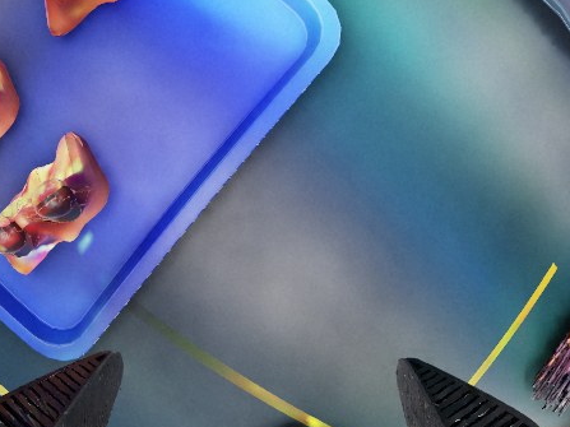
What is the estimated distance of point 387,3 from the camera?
7.94 inches

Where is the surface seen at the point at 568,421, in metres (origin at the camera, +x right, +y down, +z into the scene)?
(0.301, 0.231, 0.297)

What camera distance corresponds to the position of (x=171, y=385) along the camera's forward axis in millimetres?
210

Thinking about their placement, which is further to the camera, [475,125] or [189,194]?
[475,125]

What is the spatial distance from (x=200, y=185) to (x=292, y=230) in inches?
2.23

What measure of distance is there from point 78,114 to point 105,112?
15mm

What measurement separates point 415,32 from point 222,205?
0.504 feet

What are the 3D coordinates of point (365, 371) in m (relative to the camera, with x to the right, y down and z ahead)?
(0.051, 0.102, 0.232)

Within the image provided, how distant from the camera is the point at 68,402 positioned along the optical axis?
0.09m

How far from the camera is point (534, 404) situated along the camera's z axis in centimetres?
27.6

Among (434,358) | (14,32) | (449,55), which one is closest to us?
(14,32)

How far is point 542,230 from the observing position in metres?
0.25

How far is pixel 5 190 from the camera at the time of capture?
0.575 feet

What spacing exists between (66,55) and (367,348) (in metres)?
0.24

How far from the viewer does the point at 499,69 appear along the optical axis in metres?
0.22

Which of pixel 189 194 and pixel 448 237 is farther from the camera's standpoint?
pixel 448 237

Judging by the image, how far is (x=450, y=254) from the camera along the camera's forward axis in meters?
0.23

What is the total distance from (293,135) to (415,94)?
7.8 cm

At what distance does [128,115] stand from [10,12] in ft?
0.33

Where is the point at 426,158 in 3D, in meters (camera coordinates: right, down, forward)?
(0.085, -0.032, 0.219)

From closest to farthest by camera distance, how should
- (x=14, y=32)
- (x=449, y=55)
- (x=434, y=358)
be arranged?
(x=14, y=32), (x=449, y=55), (x=434, y=358)

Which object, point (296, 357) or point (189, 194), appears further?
point (296, 357)

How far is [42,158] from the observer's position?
17.7 cm
